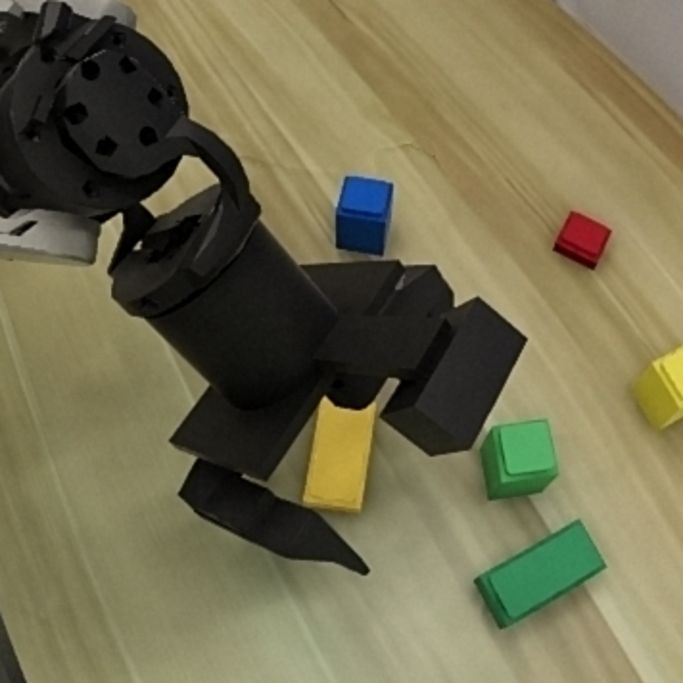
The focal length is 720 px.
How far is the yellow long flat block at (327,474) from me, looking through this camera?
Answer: 0.391 m
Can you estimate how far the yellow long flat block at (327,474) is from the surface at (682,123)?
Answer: 0.401 m
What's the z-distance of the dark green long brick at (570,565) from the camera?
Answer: 0.356 m
